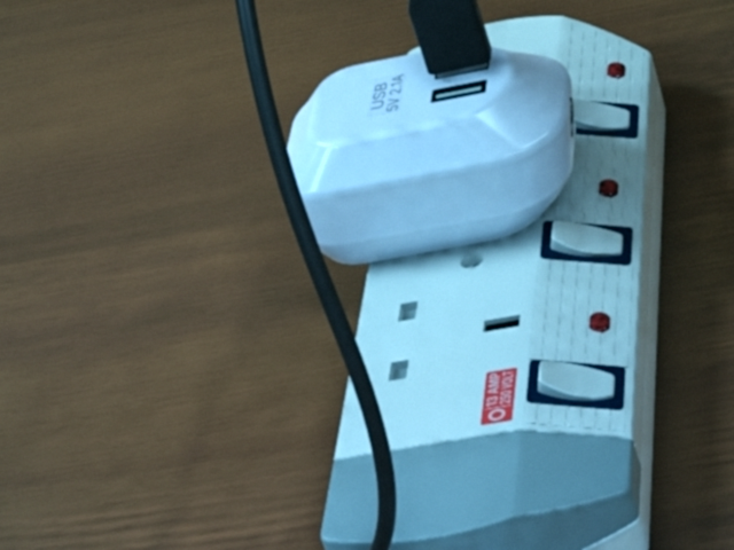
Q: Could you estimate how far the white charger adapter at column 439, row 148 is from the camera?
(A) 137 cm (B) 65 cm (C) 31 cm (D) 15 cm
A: B
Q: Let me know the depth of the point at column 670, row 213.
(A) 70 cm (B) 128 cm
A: A
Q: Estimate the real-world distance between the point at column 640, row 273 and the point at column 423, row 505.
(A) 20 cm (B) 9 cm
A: B
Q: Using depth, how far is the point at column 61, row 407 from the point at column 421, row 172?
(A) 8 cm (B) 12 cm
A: B
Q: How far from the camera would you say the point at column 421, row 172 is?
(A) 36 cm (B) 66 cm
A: B
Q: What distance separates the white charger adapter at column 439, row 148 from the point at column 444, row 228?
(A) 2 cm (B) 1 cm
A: A
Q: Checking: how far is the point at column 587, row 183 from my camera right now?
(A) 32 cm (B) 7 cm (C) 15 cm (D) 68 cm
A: D
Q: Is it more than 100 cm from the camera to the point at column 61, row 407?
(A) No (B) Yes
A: A
